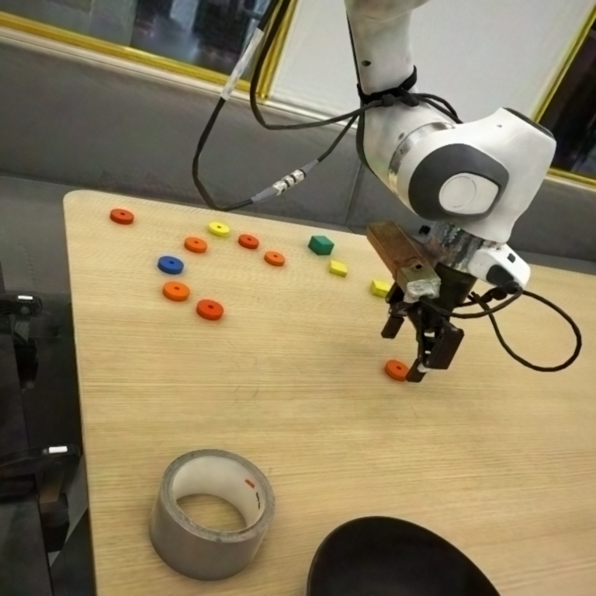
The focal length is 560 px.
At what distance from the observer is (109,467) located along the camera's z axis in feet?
1.65

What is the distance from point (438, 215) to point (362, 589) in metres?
0.36

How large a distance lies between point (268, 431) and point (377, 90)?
0.39 meters

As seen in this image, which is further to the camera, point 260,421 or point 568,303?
point 568,303

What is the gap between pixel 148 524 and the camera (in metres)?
0.47

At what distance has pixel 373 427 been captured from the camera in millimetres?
678

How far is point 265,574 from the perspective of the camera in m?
0.47

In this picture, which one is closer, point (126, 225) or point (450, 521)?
point (450, 521)

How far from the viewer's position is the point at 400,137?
0.60m

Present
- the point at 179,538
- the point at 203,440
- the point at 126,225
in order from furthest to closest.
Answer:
1. the point at 126,225
2. the point at 203,440
3. the point at 179,538

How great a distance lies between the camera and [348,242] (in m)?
1.16

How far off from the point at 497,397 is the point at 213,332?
0.43m

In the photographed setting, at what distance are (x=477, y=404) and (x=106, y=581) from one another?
55.6 centimetres

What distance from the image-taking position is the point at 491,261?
2.120ft

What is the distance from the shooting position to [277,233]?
107.7cm

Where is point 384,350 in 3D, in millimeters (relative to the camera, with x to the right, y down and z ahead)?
(129, 78, 842)

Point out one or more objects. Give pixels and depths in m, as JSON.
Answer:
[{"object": "grey tape roll", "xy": [206, 563], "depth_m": 0.432}, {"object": "blue ring", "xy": [172, 268], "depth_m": 0.812}, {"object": "green cube", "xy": [319, 245], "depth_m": 1.046}, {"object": "orange ring", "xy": [397, 373], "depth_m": 0.780}]

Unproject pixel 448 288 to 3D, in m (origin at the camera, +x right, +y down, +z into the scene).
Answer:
(0.181, -0.012, 0.681)
